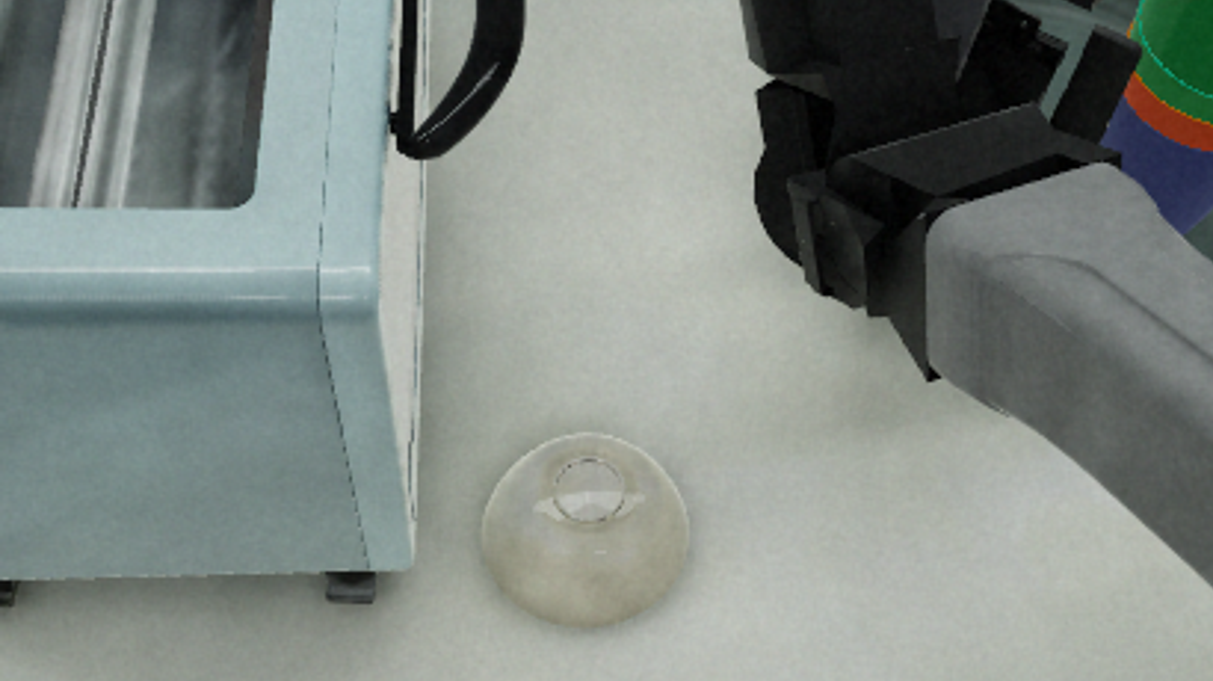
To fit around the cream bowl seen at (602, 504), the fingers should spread 0.077 m.
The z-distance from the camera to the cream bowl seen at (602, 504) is 0.623 m.
